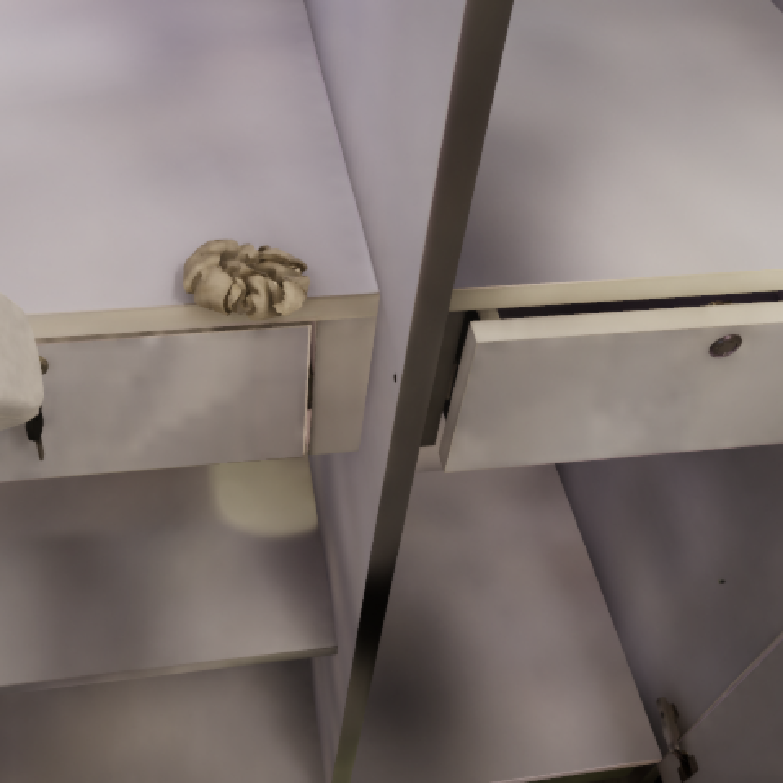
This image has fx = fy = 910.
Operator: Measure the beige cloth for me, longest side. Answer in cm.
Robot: 8.6 cm.
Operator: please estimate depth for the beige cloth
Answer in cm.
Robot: Depth: 62.3 cm.
